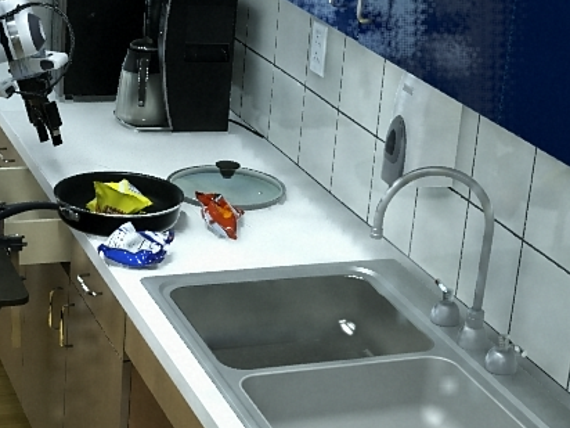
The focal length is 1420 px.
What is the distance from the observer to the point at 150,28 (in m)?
3.627

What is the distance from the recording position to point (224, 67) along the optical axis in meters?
3.645

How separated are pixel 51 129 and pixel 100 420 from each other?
26.07 inches

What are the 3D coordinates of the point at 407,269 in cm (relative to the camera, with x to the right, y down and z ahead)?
(25.0, 11.3, 291.6)

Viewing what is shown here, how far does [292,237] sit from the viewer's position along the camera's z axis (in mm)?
3041

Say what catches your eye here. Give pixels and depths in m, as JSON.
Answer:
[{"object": "black coffee maker", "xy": [197, 27], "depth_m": 3.581}]

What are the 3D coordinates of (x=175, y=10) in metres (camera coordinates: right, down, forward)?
(-0.275, -0.509, 3.548)

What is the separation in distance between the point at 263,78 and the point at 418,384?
1.325 meters

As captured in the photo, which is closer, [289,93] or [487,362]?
[487,362]

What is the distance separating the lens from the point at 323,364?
248.6 centimetres

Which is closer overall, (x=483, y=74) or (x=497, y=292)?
(x=483, y=74)

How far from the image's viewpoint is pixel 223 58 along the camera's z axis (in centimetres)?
365.1

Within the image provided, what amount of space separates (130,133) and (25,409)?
0.781 meters

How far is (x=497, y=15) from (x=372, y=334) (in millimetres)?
1074

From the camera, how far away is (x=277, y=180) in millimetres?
3346

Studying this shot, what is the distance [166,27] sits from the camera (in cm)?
355.6

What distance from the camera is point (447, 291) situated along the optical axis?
8.719 feet
